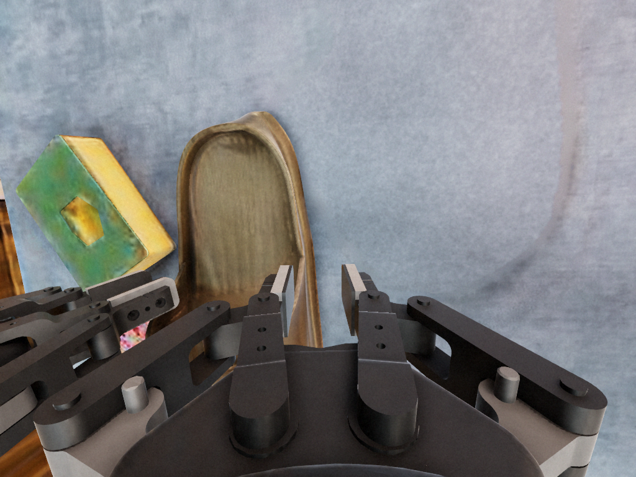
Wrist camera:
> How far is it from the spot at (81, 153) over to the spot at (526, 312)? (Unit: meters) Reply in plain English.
roughly 0.354 m
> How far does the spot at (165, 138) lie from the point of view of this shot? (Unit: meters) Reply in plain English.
I'd estimate 0.234 m.
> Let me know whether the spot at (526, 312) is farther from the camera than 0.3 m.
No.
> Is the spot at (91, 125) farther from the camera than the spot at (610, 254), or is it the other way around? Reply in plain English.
The spot at (91, 125), by depth.
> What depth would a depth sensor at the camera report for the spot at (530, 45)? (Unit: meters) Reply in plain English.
0.165 m.
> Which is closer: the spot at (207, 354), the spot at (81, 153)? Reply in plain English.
The spot at (207, 354) is closest.
